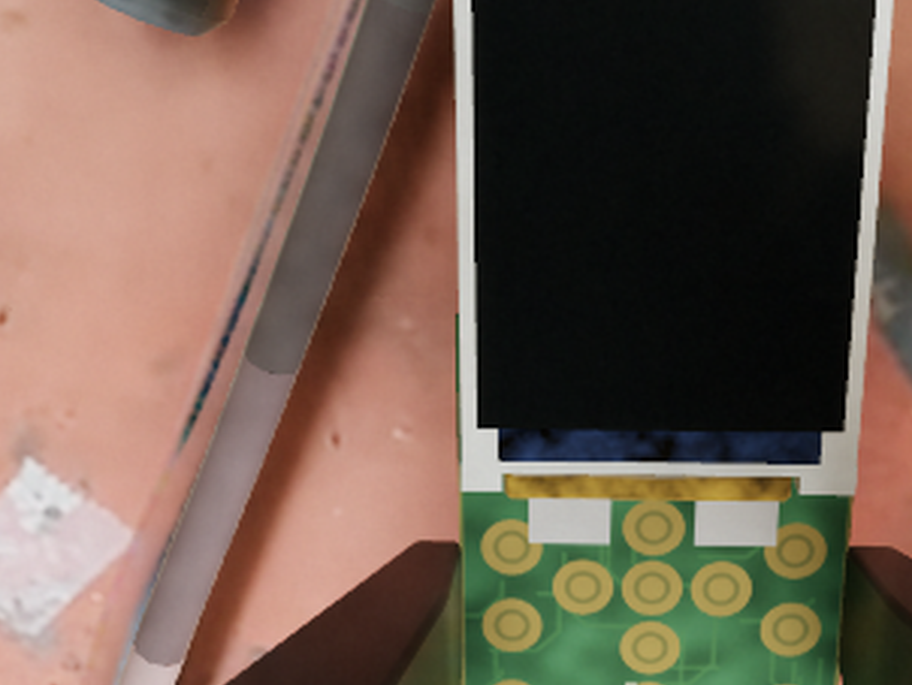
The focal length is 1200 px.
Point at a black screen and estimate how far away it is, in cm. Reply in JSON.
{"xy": [617, 64], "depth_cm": 8.9}
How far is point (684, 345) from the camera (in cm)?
9.5
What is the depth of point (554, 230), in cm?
9.2
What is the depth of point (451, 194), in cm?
12.4
